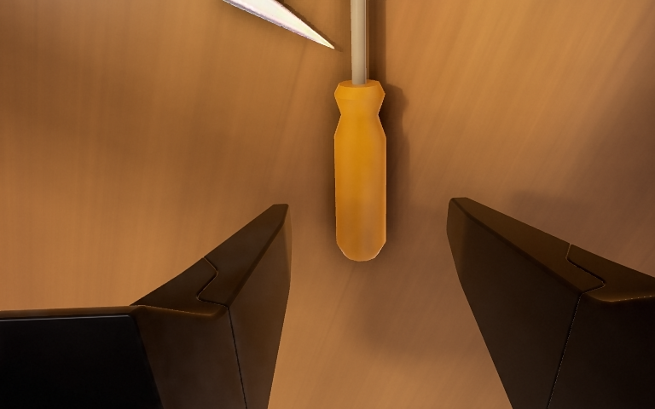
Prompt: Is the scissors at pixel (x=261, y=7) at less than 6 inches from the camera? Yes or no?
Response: Yes

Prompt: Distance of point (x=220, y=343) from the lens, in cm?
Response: 6.0 centimeters

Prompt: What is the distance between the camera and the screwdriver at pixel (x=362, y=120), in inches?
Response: 5.0 inches

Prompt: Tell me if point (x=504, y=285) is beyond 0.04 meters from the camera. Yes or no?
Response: Yes

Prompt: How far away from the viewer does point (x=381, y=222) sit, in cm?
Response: 14.1 centimeters

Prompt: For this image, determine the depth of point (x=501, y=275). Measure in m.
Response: 0.084 meters

